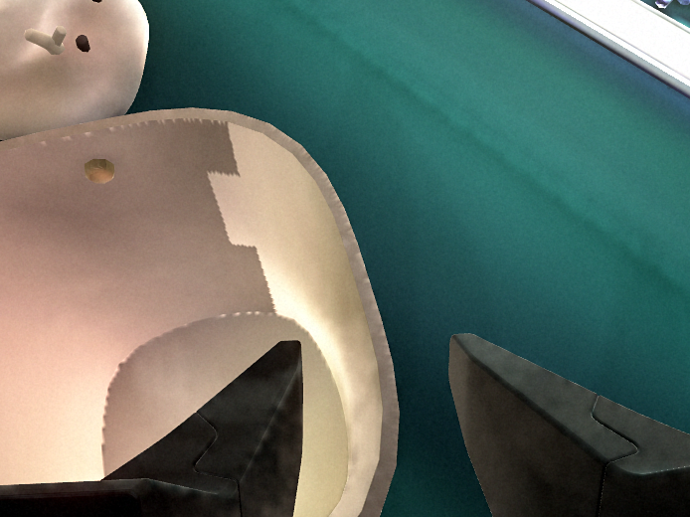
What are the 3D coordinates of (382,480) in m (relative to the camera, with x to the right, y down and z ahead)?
(0.006, 0.038, 0.097)

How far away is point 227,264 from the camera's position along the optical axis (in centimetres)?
20.0

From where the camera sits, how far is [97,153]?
0.130m

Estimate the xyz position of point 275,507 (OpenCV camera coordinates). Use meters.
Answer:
(-0.010, 0.034, 0.078)

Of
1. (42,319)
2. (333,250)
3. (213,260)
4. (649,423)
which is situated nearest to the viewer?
(649,423)

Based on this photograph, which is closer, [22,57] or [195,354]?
[195,354]

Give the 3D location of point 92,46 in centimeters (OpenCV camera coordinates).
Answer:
(-12.2, -10.3, 27.1)

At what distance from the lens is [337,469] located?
0.228 metres

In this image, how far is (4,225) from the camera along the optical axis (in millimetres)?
140

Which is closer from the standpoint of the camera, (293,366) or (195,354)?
(293,366)

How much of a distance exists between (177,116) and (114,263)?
7.2 centimetres

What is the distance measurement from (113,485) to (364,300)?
0.249ft

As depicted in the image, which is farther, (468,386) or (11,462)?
(11,462)

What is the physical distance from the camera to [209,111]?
0.414 feet

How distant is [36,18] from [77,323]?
0.178 meters

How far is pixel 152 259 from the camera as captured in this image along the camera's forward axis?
0.605 feet

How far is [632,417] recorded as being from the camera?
0.071 m

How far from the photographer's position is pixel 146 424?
23.3cm

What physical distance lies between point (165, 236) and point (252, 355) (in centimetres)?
8.9

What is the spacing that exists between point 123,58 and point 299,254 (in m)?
0.180

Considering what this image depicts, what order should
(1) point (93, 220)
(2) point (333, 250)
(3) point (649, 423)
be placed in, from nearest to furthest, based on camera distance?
1. (3) point (649, 423)
2. (2) point (333, 250)
3. (1) point (93, 220)

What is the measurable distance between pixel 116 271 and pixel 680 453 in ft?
0.542

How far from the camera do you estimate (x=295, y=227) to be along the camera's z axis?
154 millimetres
